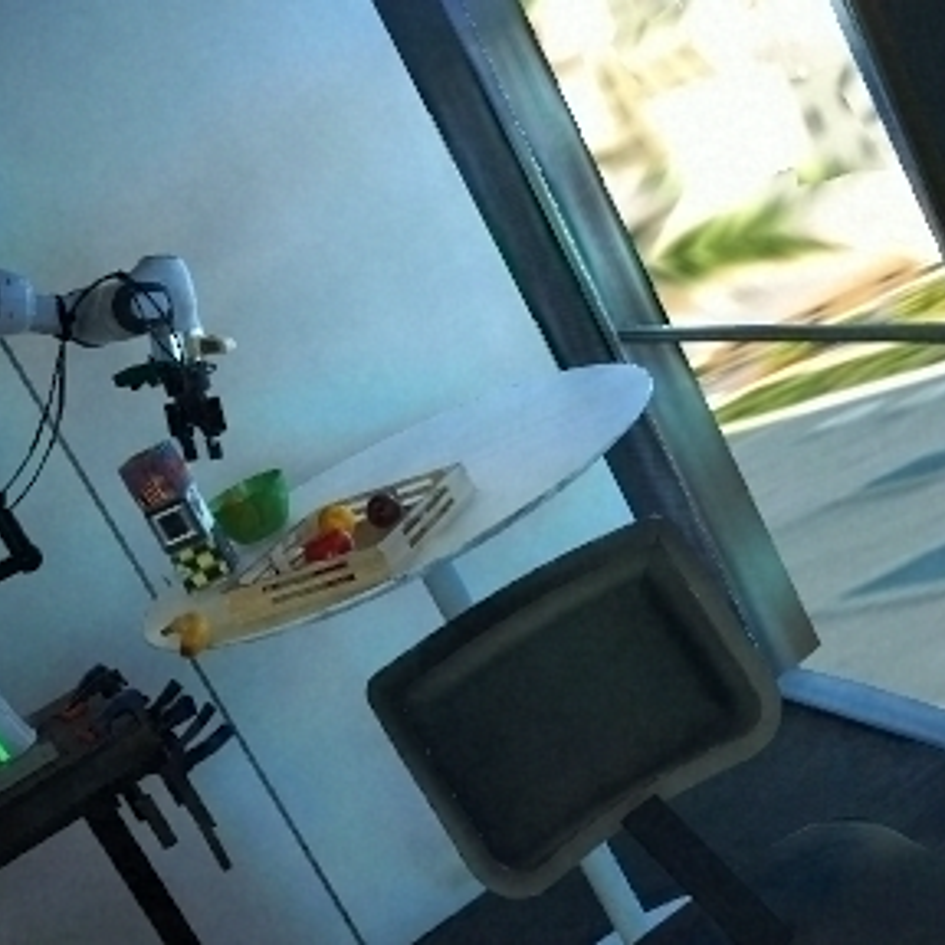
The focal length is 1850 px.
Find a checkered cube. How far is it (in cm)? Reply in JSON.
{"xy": [201, 569], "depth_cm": 301.6}
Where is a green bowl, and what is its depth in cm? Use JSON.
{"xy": [254, 493], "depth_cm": 312.1}
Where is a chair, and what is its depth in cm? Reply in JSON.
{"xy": [510, 766], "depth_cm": 235.0}
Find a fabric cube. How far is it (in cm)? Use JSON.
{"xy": [188, 510], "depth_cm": 298.8}
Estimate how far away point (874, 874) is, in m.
2.31
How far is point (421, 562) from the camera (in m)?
2.64
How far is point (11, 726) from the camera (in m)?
2.75
